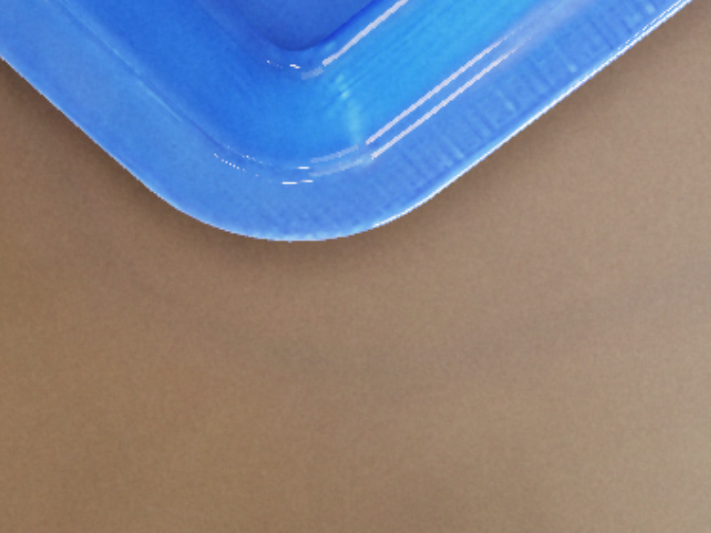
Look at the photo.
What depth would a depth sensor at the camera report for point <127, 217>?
269 mm.

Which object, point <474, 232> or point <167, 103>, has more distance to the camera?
Point <474, 232>.

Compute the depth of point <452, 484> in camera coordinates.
309 mm.

